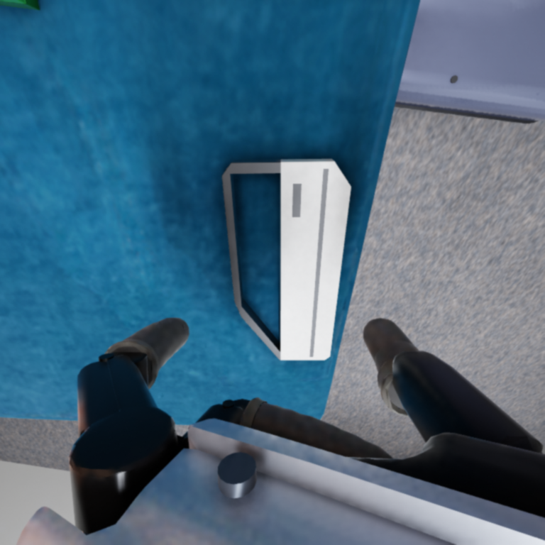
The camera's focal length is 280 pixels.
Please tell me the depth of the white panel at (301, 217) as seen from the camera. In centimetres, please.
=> 16.9 cm.
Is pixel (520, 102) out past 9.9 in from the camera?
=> Yes.
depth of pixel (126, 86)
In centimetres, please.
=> 14.7 cm.
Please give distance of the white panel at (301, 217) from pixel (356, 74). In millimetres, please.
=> 78 mm.
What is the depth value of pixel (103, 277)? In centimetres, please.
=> 20.6 cm.
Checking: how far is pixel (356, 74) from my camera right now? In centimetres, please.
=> 14.2 cm.
